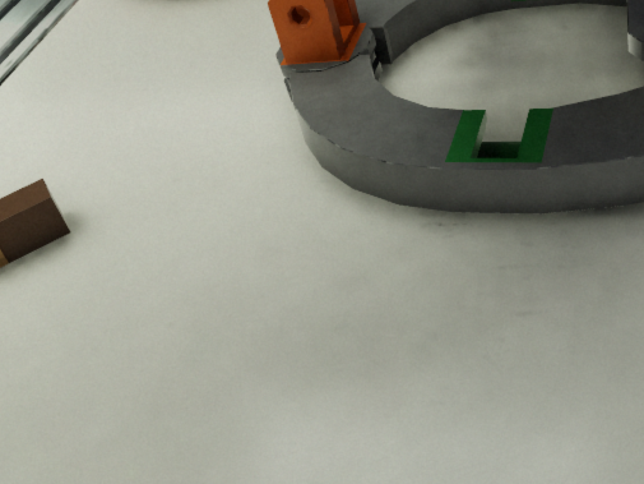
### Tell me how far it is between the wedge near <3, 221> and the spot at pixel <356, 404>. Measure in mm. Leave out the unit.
136

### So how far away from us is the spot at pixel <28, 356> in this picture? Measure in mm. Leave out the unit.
238

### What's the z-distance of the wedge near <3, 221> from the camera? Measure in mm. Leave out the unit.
265

